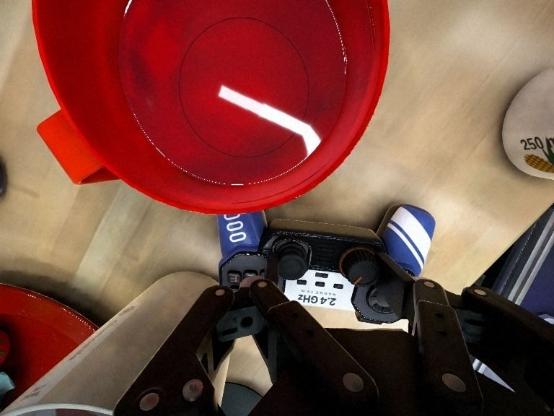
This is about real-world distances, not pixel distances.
**Please compute the straight-line distance between the spot at pixel (515, 142) and the spot at pixel (413, 219).**
3.4 inches.

**Checking: how far is the spot at pixel (515, 142) from my camera right now?**
6.4 inches.

**In this image, which is closer: the spot at pixel (241, 400) or the spot at pixel (166, 366)?**
The spot at pixel (166, 366).

**What distance is the spot at pixel (413, 219) from the camera at?**
6.4 inches.

**depth from camera for the spot at pixel (257, 331)**
4.2 inches.

**Guess how far the spot at pixel (412, 191) is from the lens.**
7.3 inches.

